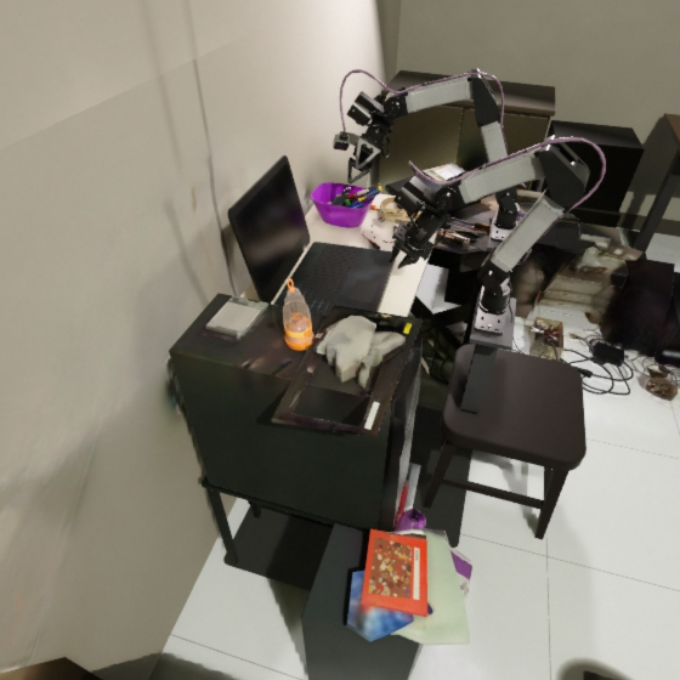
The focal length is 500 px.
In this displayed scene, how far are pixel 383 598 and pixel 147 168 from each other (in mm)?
971

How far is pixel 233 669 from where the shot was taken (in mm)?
1351

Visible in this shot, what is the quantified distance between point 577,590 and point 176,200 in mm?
1593

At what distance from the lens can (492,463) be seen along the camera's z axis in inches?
73.32

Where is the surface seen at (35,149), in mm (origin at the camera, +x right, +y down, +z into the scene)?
(-422, -264, 715)

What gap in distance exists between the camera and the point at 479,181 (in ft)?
3.483

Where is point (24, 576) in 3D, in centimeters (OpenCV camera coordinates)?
(-52.2, 39.3, 83.2)

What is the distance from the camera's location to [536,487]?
1782mm

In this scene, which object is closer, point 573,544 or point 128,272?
point 128,272

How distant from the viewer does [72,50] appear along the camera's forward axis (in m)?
0.746

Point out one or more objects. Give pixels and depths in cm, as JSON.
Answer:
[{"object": "black laptop", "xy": [273, 205], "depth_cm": 128.6}, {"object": "thin red book", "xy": [400, 589], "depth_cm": 102.3}, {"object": "clear orange plastic bottle", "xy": [301, 338], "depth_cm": 94.1}, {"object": "crumpled grey cloth", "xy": [350, 340], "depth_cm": 90.1}]

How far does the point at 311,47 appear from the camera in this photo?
5.468 feet

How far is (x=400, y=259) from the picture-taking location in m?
1.502

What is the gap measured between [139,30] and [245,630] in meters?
1.479

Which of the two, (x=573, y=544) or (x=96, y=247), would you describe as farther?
(x=573, y=544)

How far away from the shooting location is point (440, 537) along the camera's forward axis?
1.138 meters

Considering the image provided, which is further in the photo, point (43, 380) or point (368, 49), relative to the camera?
point (368, 49)

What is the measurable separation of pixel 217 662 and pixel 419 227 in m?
1.291
